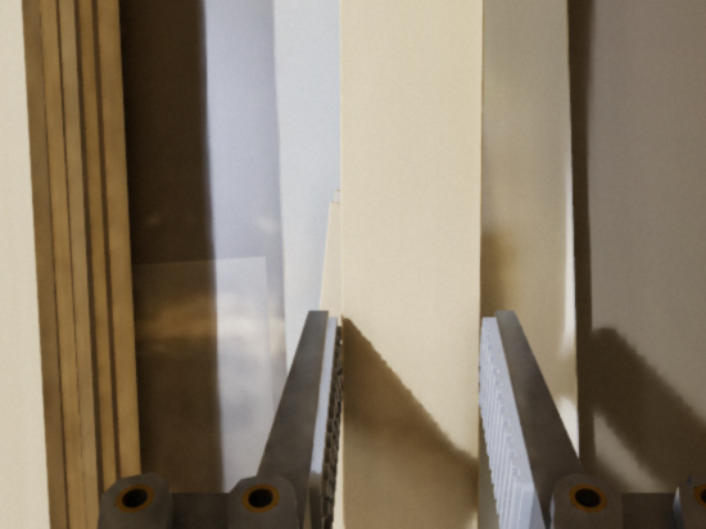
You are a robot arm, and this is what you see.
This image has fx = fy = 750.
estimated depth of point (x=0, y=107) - 198 millimeters.
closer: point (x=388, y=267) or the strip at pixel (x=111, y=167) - Point (x=388, y=267).
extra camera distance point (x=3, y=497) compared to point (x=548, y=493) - 77 millimeters.
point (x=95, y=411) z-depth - 239 millimeters.
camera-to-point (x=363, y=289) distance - 180 millimeters.
